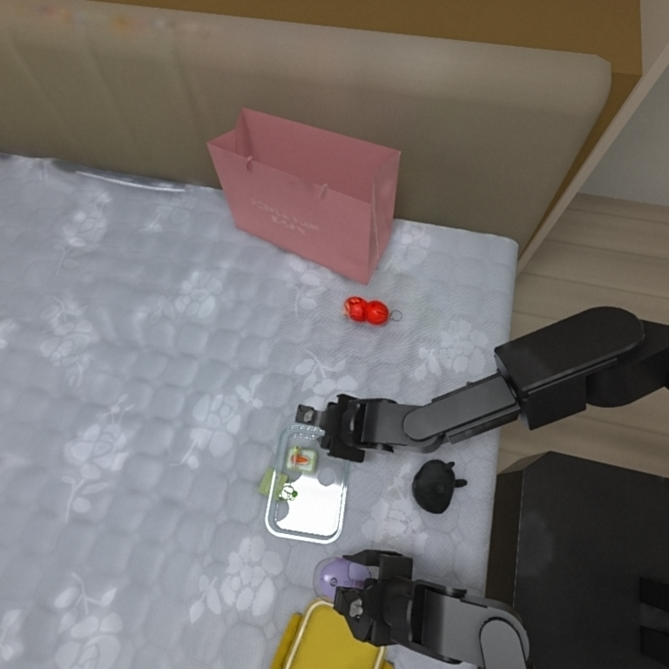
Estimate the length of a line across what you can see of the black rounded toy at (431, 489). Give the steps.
Physical span ≈ 9.7 cm
Opposite edges: (419, 505), (454, 462)
Span in pixels = √((454 - 419)² + (505 - 462)²) = 55 px
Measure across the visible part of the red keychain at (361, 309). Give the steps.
Physical span ≈ 9.9 cm
Opposite edges: (343, 306), (389, 315)
Span in pixels = √((389 - 343)² + (315 - 306)²) = 47 px
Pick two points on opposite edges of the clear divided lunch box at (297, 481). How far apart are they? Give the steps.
Physical span ≈ 13.6 cm
Opposite edges: (270, 477), (347, 490)
Span in pixels = √((347 - 270)² + (490 - 477)²) = 78 px
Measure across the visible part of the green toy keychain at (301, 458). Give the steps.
Physical span ≈ 5.2 cm
Opposite edges: (287, 456), (315, 461)
Span in pixels = √((315 - 287)² + (461 - 456)²) = 28 px
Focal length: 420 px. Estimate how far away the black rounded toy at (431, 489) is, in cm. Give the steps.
Depth = focal length · physical span / span in pixels = 420 · 9.7 / 55 = 74.1 cm
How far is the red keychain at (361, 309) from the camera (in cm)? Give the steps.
Depth = focal length · physical span / span in pixels = 420 · 9.9 / 47 = 88.5 cm
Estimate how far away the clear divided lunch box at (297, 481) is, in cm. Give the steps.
Depth = focal length · physical span / span in pixels = 420 · 13.6 / 78 = 73.2 cm
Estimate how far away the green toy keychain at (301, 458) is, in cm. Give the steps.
Depth = focal length · physical span / span in pixels = 420 · 5.2 / 28 = 78.0 cm
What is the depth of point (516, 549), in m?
0.961
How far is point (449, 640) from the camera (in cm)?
46.2
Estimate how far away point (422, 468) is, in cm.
74.7
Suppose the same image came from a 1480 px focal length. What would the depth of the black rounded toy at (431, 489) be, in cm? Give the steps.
Depth = focal length · physical span / span in pixels = 1480 · 9.7 / 55 = 261.0 cm
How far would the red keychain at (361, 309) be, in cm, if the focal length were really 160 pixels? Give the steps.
Depth = focal length · physical span / span in pixels = 160 · 9.9 / 47 = 33.7 cm
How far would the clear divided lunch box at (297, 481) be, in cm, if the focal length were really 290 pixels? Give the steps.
Depth = focal length · physical span / span in pixels = 290 · 13.6 / 78 = 50.6 cm
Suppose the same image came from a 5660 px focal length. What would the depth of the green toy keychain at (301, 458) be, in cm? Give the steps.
Depth = focal length · physical span / span in pixels = 5660 · 5.2 / 28 = 1051.1 cm
